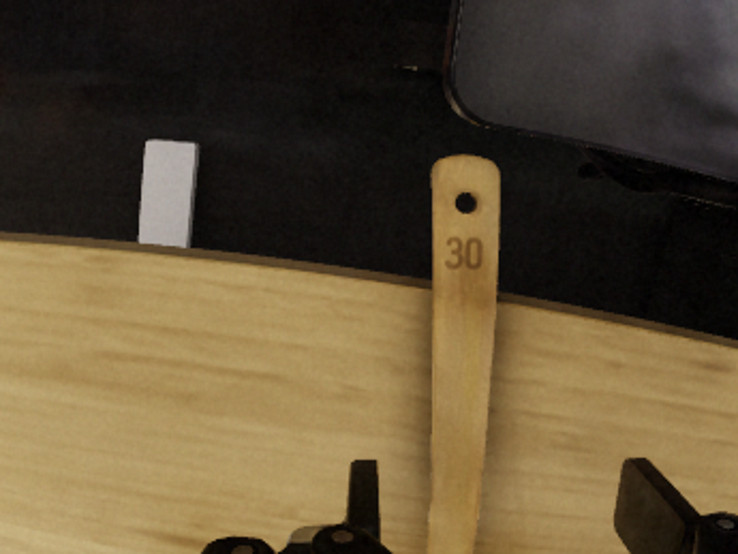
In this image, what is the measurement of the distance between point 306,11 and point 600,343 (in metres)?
0.765

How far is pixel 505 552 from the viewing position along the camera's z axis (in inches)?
10.34

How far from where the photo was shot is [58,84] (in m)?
0.887

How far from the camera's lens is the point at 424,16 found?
858 millimetres

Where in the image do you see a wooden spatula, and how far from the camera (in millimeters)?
[458,431], 228 millimeters

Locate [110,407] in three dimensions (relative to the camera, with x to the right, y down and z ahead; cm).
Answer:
(-11.0, 5.1, 24.9)

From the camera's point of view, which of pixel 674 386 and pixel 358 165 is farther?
pixel 358 165

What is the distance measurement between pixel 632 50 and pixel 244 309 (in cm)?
16.7

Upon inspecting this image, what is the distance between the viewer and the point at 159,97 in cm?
89.4

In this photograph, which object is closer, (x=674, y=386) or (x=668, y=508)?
(x=668, y=508)

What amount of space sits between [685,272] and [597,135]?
748mm

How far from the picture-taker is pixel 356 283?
0.234 metres

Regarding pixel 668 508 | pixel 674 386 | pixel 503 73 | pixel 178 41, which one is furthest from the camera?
pixel 178 41

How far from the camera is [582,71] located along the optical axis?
0.650ft

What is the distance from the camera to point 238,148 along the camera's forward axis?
0.915 m

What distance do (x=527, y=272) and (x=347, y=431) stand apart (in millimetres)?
751

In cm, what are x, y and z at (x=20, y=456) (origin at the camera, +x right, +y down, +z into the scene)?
(-16.3, 7.6, 25.7)

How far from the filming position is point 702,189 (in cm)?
25.7
